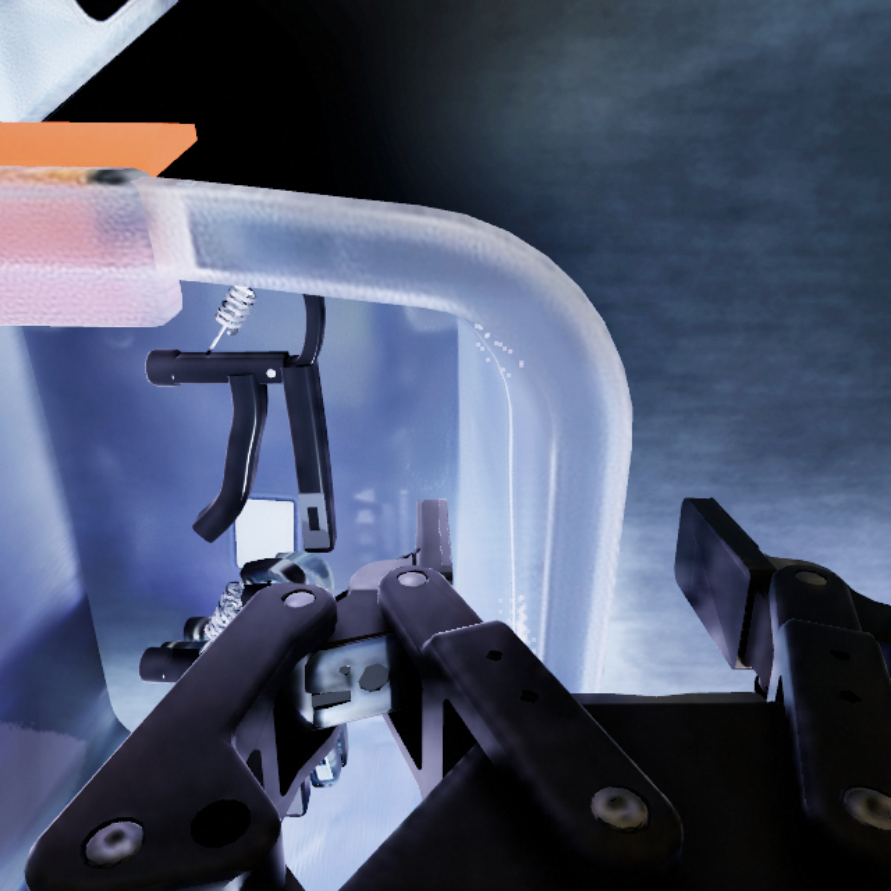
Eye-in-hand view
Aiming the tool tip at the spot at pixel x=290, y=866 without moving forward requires 11 centimeters left and 27 centimeters down.
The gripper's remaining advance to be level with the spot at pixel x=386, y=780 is 20 centimeters.
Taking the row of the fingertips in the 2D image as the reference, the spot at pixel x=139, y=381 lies above it.
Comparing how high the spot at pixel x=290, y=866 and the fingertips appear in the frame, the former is lower.
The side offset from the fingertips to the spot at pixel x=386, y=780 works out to 6 centimeters left.
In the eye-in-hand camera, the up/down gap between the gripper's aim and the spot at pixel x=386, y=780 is 27 centimeters down.
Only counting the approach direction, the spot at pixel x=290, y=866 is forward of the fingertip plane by 15 centimeters.
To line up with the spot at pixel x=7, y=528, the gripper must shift left.
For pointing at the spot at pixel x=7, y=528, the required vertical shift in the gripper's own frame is down.
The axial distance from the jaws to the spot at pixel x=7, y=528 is 16 centimeters.
